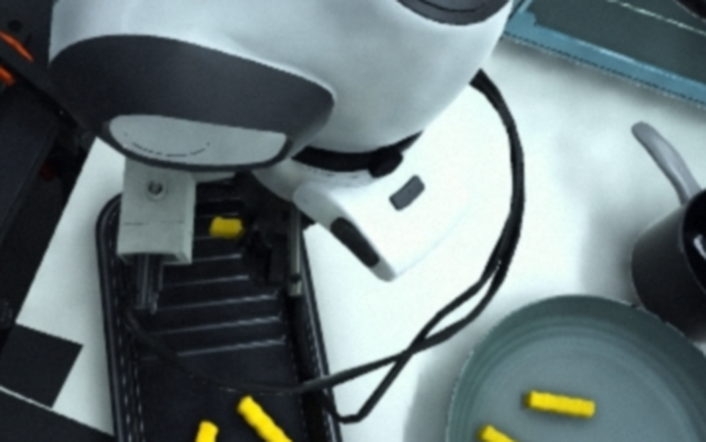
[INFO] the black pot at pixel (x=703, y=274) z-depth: 31.1 inches
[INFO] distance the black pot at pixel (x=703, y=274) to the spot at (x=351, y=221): 18.4 inches
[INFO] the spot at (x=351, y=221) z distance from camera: 17.0 inches
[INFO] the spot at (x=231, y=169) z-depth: 14.5 inches
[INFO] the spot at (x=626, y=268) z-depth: 30.5 inches
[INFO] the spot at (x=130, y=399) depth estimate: 23.5 inches
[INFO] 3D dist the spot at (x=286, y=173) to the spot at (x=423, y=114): 3.6 inches
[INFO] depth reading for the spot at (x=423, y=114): 14.3 inches
